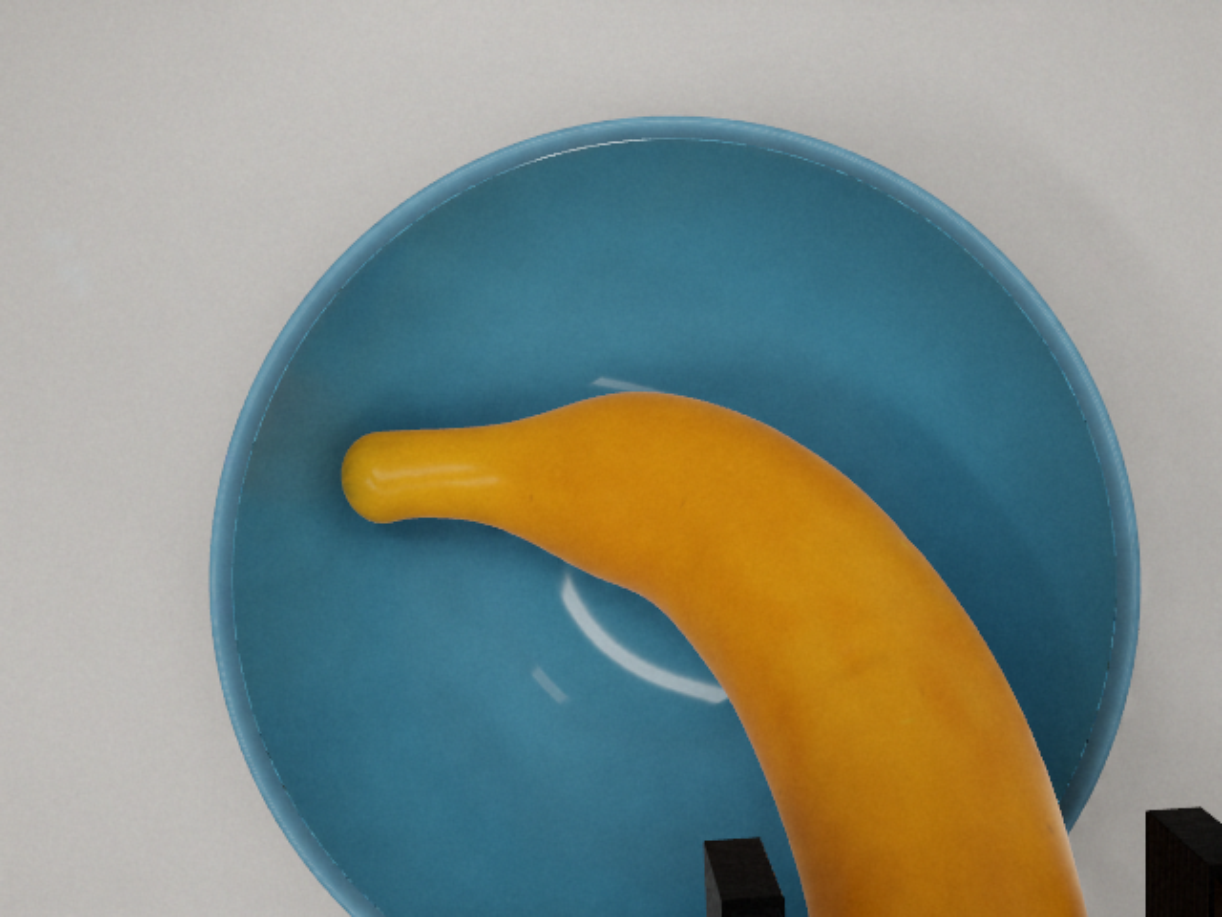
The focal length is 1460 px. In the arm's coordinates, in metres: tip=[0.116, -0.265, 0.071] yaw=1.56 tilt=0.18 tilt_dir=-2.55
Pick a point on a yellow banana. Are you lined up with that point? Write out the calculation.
Yellow banana: pixel (825, 677)
Going straight down, the gripper lands at: (919, 829)
Offset right in the picture ~ -0.016 m
Offset up in the picture ~ 0.029 m
Picture right, in the arm's axes = (cos(yaw), sin(yaw)) = (cos(1.56), sin(1.56)) = (0.011, 1.000)
Picture up, in the arm's axes = (-sin(yaw), cos(yaw)) = (-1.000, 0.011)
Move = offset right * picture right + offset up * picture up = -0.016 * (0.011, 1.000) + 0.029 * (-1.000, 0.011) = (-0.029, -0.016) m
Goal = tip + move = (0.116, -0.265) + (-0.029, -0.016) = (0.087, -0.281) m
Distance to move = sqrt((-0.029)**2 + (-0.016)**2) = 0.033 m
Lined up (within 0.02 m)? 0.033 >= 0.02, so no
